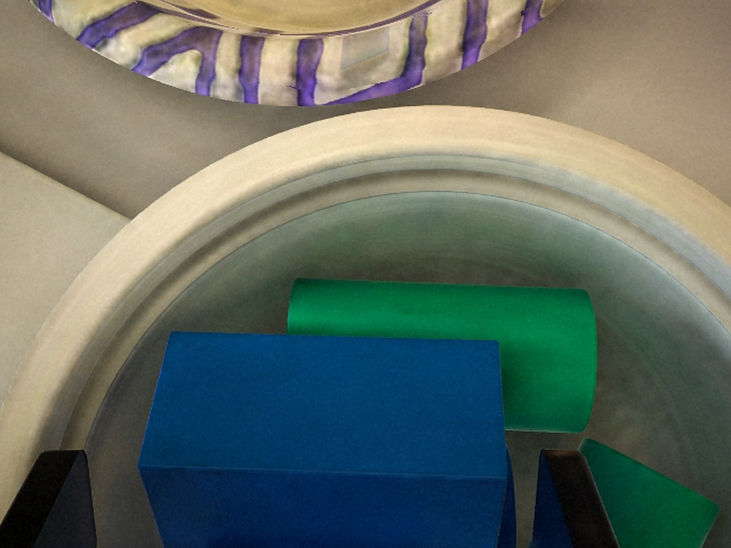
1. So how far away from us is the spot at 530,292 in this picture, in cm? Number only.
19.5
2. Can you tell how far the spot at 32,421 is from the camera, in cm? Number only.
16.5
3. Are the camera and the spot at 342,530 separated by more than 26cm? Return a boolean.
False
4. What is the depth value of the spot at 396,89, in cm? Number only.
19.3
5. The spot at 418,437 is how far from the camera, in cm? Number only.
15.9
